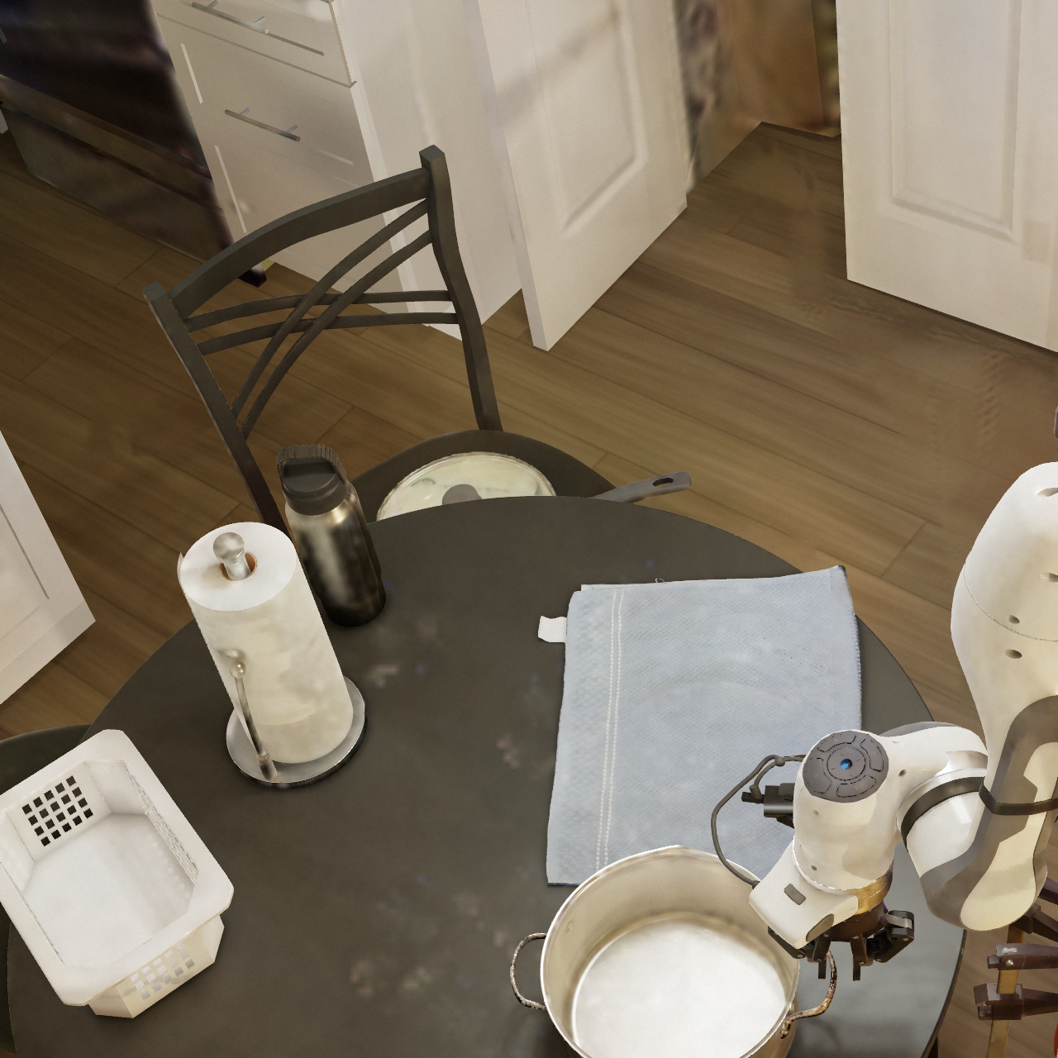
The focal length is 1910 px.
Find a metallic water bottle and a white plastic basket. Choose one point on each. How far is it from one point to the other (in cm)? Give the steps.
Metallic water bottle: at (330, 569), depth ≈ 226.4 cm
White plastic basket: at (83, 891), depth ≈ 216.1 cm
Gap across the image ≈ 45.0 cm
Depth gap = 226.4 - 216.1 = 10.3 cm
Distance = √(gap across the image² + depth gap²) = √(45.0² + 10.3²) = 46.2 cm
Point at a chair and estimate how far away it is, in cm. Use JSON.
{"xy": [583, 485], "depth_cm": 282.5}
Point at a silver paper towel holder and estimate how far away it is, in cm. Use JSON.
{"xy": [250, 764], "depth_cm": 222.6}
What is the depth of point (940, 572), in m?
3.218
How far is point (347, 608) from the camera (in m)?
2.324
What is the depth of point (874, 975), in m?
1.943
